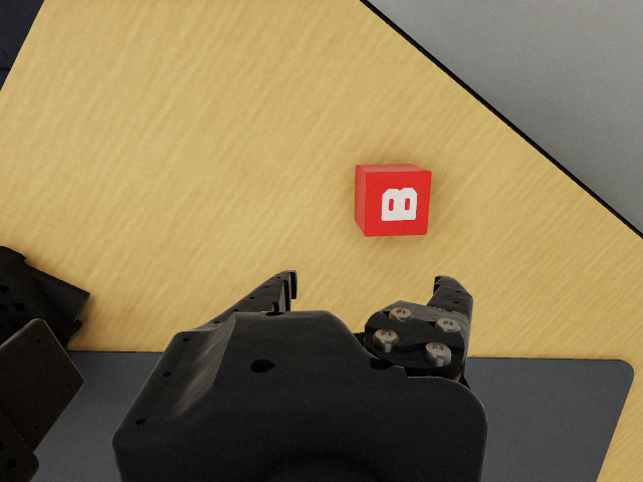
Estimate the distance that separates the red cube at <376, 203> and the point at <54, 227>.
Approximately 16.0 centimetres
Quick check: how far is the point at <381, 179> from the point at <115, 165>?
Approximately 12.8 centimetres
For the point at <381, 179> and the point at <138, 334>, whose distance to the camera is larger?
The point at <138, 334>
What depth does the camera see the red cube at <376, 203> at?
Approximately 17.7 centimetres
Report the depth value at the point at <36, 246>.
Approximately 19.9 centimetres
